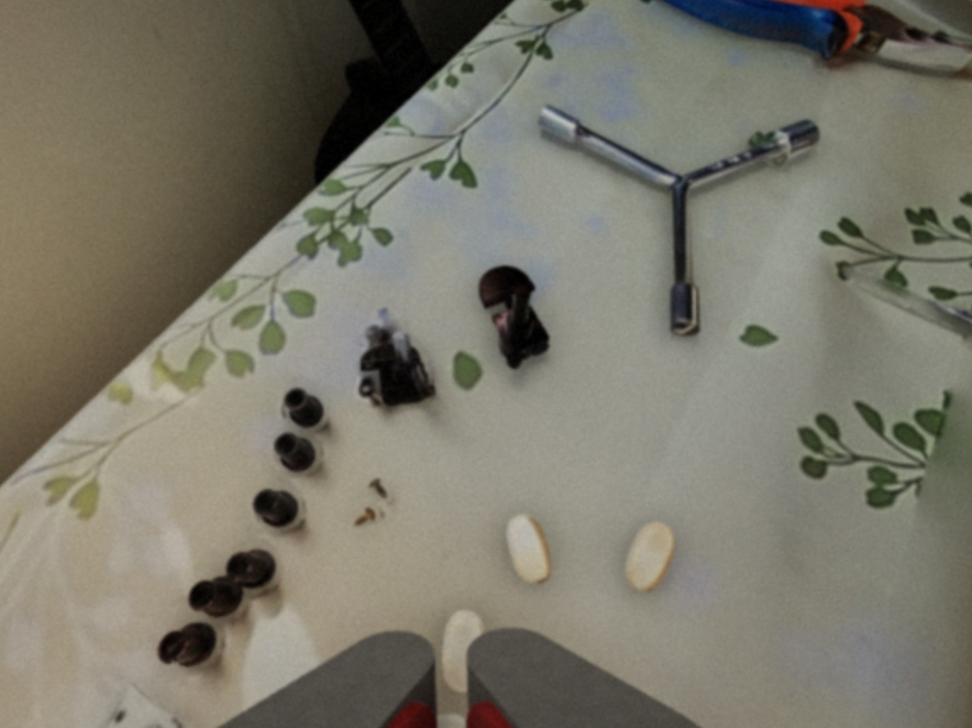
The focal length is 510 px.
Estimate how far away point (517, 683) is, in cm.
9.8
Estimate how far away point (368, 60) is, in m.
0.54
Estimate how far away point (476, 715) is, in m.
0.10
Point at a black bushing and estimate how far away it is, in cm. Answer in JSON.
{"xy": [302, 413], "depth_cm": 17.2}
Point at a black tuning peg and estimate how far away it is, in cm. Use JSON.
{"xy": [395, 390], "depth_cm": 17.5}
